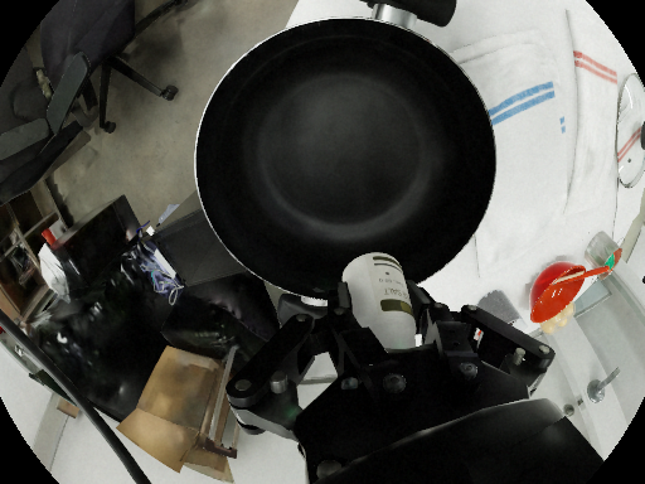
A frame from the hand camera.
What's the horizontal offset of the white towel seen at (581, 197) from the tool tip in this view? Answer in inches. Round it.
Right 16 inches

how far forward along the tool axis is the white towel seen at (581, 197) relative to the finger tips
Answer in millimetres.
Approx. 119 millimetres

